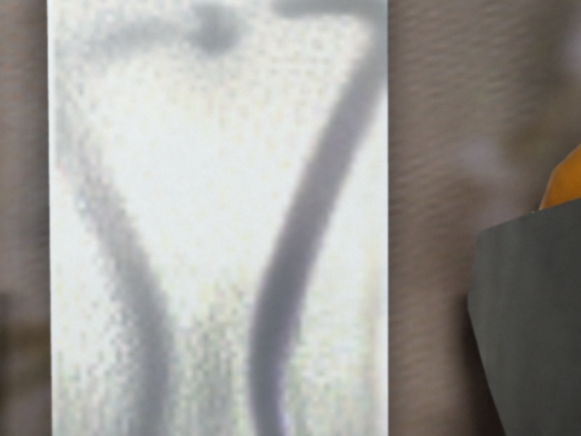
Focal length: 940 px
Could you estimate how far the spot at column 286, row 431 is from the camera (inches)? 5.0 inches
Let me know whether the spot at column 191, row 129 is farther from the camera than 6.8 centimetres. Yes
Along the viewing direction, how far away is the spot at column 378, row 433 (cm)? 12.9 centimetres
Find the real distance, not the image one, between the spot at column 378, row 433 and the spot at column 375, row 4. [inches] 2.3 inches
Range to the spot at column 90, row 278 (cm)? 12.4 centimetres
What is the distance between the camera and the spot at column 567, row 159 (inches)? 4.7 inches
